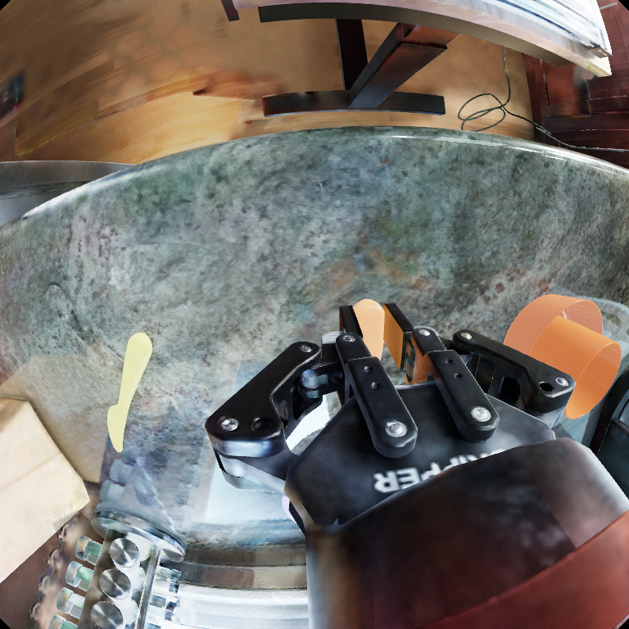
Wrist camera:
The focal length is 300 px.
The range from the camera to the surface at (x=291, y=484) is 0.066 m.
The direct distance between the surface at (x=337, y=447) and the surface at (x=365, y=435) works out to 0.009 m.
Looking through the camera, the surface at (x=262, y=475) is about 0.076 m away.
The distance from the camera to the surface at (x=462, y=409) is 0.075 m.
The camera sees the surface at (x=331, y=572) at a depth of 0.038 m.
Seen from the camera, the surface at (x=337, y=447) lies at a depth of 0.075 m.
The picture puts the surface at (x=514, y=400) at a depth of 0.105 m.
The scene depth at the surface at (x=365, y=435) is 0.078 m.
